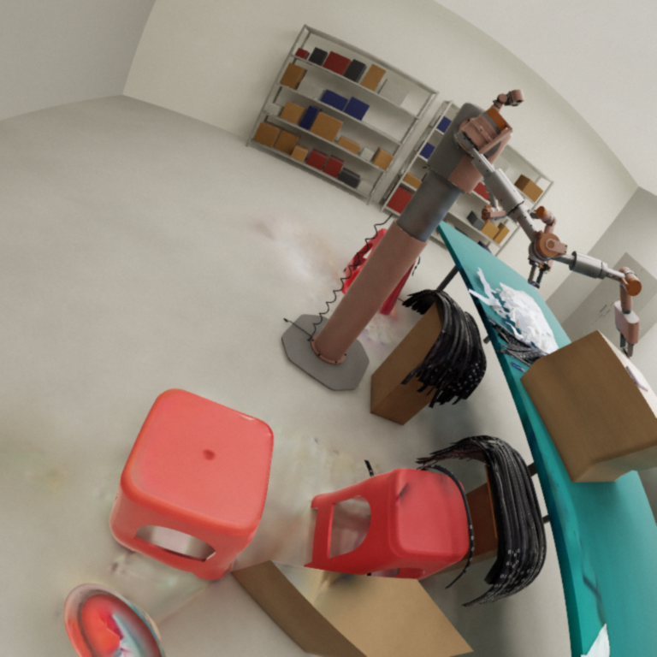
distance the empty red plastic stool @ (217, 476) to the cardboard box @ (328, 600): 0.39 metres
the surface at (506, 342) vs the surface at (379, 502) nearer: the surface at (379, 502)
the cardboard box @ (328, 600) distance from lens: 0.60 metres
